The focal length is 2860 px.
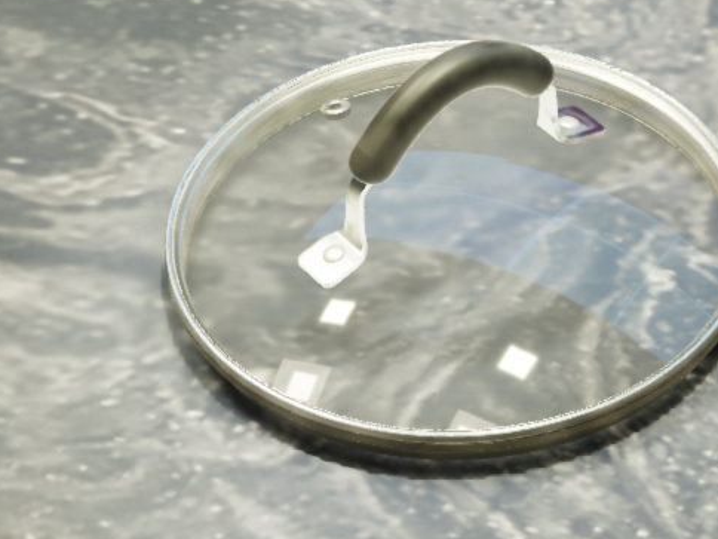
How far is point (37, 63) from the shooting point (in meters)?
0.90

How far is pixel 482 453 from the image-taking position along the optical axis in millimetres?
766

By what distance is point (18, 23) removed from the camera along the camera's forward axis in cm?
91.9

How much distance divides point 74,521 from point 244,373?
6.1cm

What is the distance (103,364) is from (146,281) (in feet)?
0.12

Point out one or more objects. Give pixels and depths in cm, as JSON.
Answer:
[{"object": "glass pot lid", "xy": [568, 278], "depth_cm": 78.3}]

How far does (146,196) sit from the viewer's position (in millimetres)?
854

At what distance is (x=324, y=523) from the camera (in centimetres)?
75.5

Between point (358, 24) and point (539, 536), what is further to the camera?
point (358, 24)

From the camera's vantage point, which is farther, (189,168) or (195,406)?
(189,168)

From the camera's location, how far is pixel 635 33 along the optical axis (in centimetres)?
89.7

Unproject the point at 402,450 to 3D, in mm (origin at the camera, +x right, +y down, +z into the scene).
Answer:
(12, 48, 767)

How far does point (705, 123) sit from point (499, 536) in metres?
0.17

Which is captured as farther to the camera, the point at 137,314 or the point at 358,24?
the point at 358,24

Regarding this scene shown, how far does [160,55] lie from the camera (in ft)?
2.96

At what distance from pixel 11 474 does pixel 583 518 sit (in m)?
0.15

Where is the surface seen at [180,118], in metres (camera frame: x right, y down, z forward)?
(-0.055, -0.047, 0.880)

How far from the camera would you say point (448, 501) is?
29.87 inches
